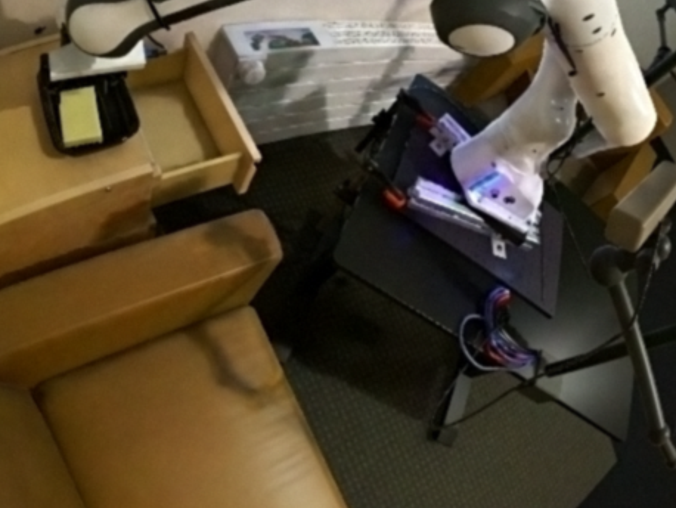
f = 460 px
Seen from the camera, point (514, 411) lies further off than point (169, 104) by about 74 cm.
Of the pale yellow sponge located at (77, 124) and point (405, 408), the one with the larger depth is point (405, 408).
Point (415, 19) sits 142 cm from the camera.
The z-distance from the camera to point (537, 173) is 82 cm.
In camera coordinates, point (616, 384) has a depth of 97 cm.
